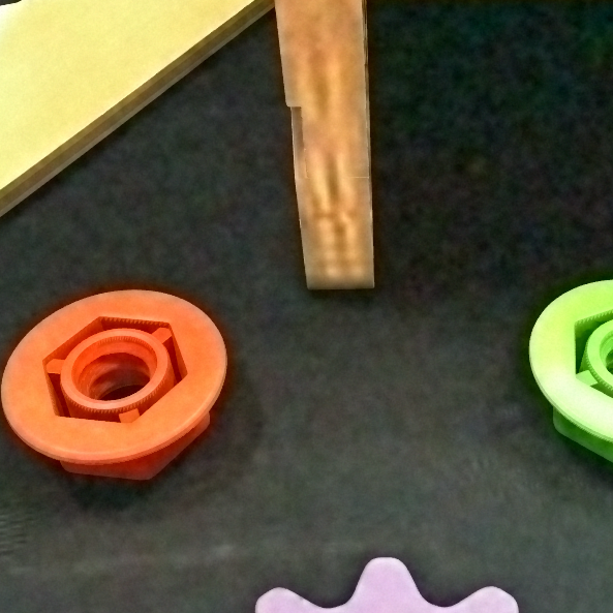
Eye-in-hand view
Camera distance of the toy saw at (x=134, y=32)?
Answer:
233 mm
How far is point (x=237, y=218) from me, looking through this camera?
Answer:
194 mm
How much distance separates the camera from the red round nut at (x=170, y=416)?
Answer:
144 mm
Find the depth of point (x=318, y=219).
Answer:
165 mm
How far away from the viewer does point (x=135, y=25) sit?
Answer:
235 mm
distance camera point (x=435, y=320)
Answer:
172 mm
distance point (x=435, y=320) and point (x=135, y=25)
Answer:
114 mm
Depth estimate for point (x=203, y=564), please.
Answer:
142 mm
